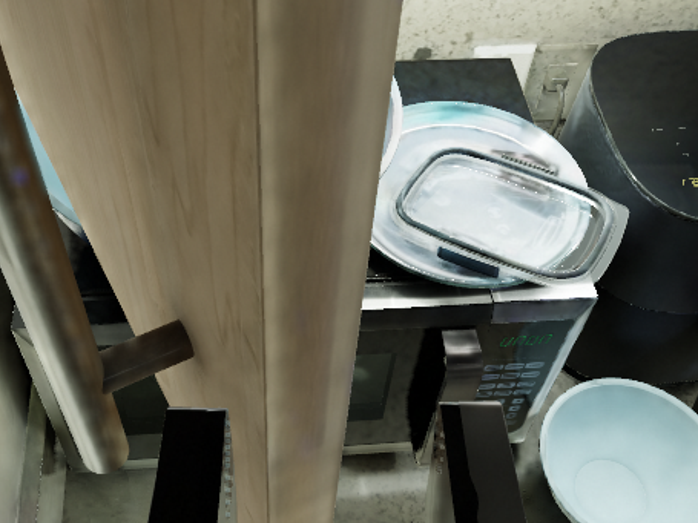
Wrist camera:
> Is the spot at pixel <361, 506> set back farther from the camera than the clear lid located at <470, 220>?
Yes
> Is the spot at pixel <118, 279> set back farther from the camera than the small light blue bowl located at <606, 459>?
No
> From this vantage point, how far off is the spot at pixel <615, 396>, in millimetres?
About 912 millimetres
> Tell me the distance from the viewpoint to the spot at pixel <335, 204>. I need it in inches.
About 4.6 inches
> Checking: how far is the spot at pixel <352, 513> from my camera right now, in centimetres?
About 87.5 centimetres
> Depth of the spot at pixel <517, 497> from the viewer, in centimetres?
About 9.0 centimetres
